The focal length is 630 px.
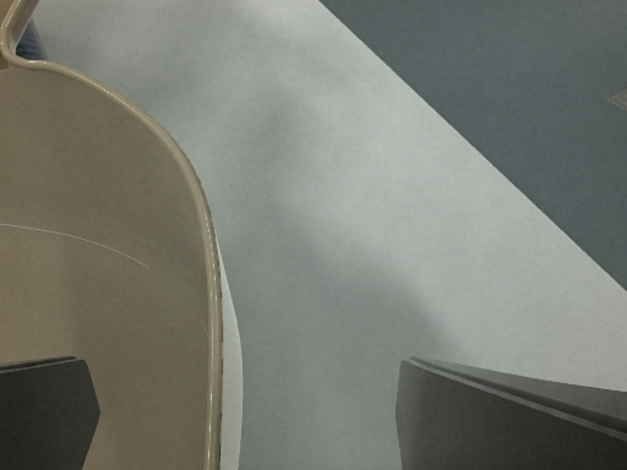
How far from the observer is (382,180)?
0.282 meters

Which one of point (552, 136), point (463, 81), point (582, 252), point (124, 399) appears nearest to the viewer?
point (124, 399)

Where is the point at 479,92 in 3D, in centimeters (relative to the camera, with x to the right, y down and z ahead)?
(36.4, -31.3, 139.3)

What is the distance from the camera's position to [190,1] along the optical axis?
15.90 inches

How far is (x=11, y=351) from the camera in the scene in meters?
0.194

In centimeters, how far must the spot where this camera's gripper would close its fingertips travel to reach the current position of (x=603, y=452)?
6.5

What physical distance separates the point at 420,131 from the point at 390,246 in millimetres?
69

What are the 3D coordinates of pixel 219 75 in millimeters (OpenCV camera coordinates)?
(-52, -88, 349)

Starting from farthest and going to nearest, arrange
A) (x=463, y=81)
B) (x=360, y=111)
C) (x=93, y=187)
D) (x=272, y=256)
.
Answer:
(x=463, y=81) → (x=360, y=111) → (x=272, y=256) → (x=93, y=187)

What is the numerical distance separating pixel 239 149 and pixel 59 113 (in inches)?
5.03

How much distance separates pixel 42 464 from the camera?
0.241 feet

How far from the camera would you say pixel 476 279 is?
9.53 inches

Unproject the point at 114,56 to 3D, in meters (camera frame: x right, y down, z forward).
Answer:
(-0.118, -0.106, 0.377)

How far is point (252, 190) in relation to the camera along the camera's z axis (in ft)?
0.950

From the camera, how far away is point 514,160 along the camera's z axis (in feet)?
4.101

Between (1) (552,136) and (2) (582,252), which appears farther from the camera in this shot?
(1) (552,136)

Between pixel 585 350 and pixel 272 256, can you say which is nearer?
pixel 585 350

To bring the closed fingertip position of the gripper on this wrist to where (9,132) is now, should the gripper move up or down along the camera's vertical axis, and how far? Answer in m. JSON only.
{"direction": "up", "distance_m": 0.053}

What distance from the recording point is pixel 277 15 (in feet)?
1.243

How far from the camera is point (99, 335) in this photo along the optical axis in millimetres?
193

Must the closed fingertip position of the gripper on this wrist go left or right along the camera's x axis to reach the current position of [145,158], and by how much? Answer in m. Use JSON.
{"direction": "left", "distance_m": 0.037}

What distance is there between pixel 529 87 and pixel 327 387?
4.267 feet

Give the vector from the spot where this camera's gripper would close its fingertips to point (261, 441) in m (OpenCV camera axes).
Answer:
(-0.008, 0.049, 0.124)

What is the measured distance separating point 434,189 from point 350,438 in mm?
115

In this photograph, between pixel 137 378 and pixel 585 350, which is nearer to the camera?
pixel 137 378

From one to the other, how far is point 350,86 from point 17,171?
6.87 inches

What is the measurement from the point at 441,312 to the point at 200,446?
0.351ft
